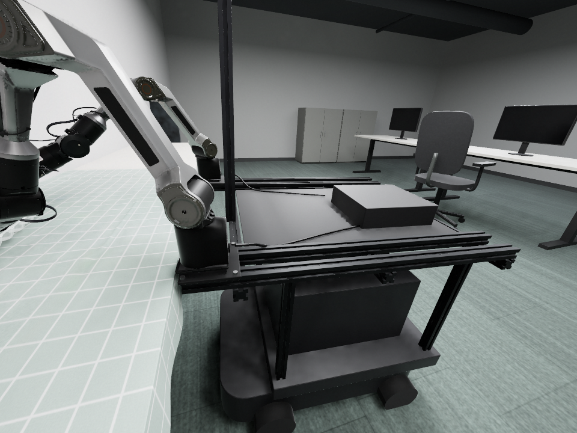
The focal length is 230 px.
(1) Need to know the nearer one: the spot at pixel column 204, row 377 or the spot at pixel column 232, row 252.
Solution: spot at pixel column 232, row 252
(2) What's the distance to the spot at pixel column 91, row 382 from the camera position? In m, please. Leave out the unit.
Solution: 0.243
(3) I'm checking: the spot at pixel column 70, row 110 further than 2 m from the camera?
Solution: No.
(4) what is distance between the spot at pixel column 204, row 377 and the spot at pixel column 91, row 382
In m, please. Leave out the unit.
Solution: 0.883
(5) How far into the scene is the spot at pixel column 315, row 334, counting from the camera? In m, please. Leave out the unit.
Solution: 0.816
